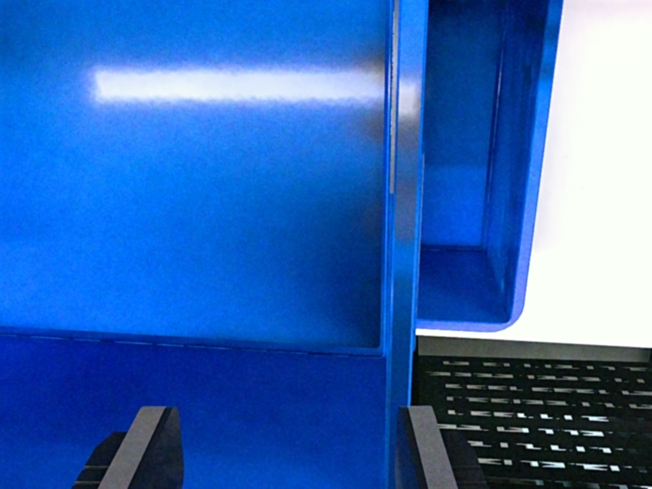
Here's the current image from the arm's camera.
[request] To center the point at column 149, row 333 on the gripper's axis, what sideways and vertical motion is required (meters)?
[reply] 0.14 left; 0.15 down
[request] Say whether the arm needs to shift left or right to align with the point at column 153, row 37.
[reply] left
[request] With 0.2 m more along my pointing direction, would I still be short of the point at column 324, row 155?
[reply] yes
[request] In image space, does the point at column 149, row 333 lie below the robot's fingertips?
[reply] no
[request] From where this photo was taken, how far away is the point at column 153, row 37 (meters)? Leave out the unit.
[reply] 0.39
